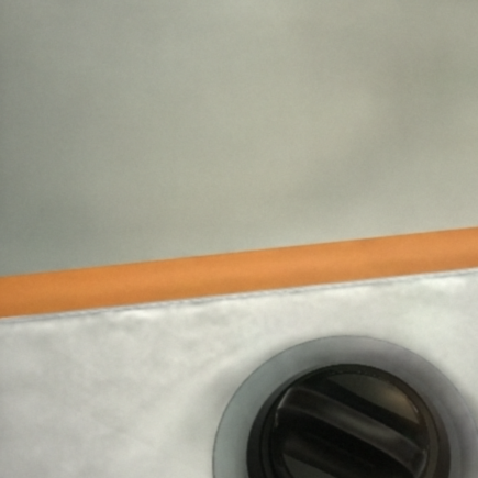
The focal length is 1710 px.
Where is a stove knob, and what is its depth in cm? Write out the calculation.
Pixel: (343, 476)
Opposite edges: (247, 443), (449, 443)
Size in pixels = 449 − 247 = 202 px
Real size ≈ 3.6 cm
Distance = focal length × real size ÷ size in pixels = 1710 × 3.6 ÷ 202 = 30.5 cm
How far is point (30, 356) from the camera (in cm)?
31.2
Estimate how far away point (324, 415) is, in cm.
28.8
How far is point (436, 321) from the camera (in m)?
0.321
